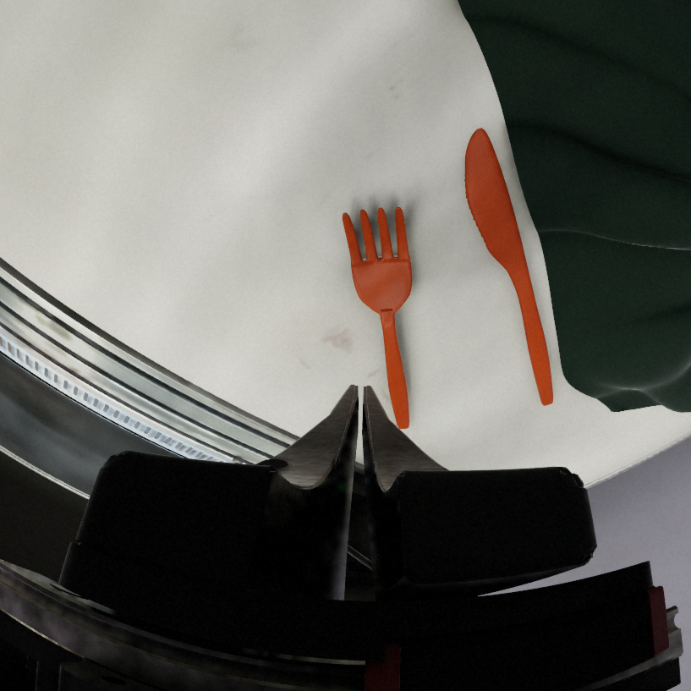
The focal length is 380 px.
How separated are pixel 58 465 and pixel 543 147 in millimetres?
673

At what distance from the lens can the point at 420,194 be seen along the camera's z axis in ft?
0.475

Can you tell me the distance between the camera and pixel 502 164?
13.1cm

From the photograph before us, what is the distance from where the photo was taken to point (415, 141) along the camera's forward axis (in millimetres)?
129

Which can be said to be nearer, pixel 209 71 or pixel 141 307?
pixel 209 71

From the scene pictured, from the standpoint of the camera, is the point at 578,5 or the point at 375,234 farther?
the point at 375,234

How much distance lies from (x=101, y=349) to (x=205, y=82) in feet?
0.672

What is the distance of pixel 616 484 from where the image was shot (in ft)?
1.392

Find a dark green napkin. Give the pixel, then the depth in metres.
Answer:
(584, 55), 0.089 metres

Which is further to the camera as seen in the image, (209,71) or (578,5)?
(209,71)

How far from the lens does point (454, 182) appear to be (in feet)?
0.457

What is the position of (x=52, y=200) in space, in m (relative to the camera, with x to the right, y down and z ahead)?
(-0.156, -0.072, 0.151)

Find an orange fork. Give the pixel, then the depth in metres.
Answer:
[371, 275], 0.173 metres

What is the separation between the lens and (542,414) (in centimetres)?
25.6

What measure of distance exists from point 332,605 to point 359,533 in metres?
0.325

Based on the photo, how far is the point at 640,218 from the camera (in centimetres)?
12.2

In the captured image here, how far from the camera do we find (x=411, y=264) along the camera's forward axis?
17.1 centimetres

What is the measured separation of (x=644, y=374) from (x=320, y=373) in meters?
0.210

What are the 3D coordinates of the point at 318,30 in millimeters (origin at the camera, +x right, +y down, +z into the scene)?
(-12, -107, 100)
